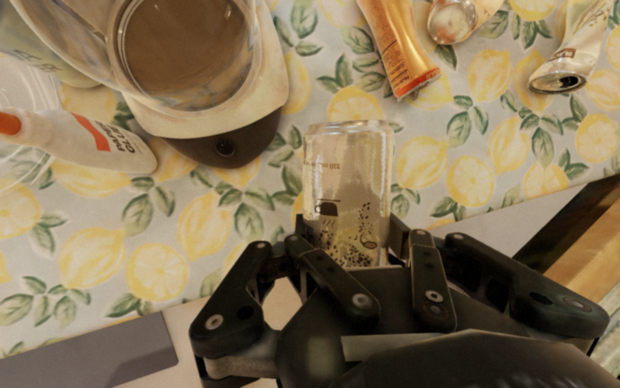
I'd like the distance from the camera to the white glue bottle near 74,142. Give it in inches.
Depth: 6.3 in.
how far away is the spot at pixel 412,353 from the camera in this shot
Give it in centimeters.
The depth is 3.5 cm.
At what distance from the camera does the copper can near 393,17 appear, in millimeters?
Roughly 222 mm from the viewpoint.
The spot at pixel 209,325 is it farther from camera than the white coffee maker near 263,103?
Nope
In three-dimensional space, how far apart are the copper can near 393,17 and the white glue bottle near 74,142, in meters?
Close to 0.327 m.
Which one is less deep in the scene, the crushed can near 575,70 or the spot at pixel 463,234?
It looks like the spot at pixel 463,234 is nearer.
